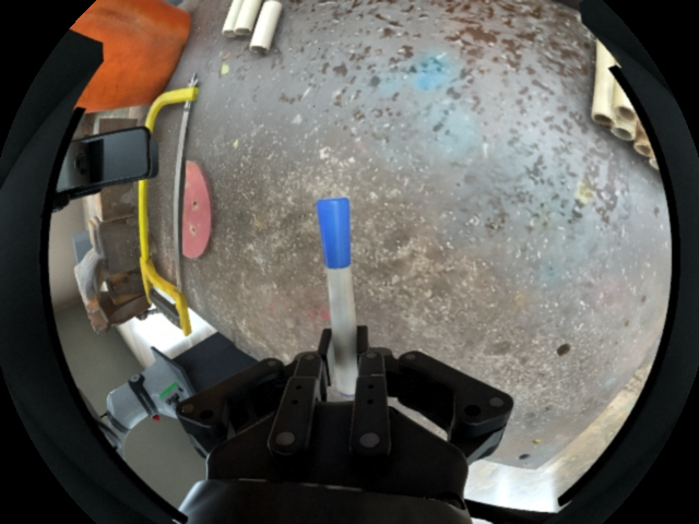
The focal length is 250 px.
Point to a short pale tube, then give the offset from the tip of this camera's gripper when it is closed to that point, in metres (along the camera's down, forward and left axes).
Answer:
(253, 7), offset (-0.351, 0.006, 0.110)

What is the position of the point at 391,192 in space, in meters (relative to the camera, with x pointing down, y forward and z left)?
(-0.056, 0.195, -0.034)

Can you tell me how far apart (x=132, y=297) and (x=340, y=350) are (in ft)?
1.743

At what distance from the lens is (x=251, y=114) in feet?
0.743

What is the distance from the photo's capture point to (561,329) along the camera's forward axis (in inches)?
6.29

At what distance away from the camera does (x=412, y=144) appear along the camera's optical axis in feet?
0.579

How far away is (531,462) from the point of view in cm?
19.8

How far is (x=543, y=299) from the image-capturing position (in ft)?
0.535

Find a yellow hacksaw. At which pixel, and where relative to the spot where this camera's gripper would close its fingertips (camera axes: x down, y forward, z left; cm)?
(180,320), offset (5.5, 22.0, 30.9)

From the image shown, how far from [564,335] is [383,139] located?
0.765 feet

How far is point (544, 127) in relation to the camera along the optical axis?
0.129 metres

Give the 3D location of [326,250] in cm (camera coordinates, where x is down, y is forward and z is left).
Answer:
(-0.6, 13.3, 1.2)

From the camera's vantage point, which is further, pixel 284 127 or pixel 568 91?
pixel 284 127

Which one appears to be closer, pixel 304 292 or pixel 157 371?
pixel 304 292

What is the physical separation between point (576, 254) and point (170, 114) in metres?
0.547

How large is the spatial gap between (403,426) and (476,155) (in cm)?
17.8

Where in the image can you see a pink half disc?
[203,217]

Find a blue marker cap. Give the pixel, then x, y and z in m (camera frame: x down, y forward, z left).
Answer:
(332, 246), at (-0.008, 0.130, 0.009)

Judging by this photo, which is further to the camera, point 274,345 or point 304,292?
point 274,345

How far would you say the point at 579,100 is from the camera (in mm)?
106

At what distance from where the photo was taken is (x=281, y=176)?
232mm
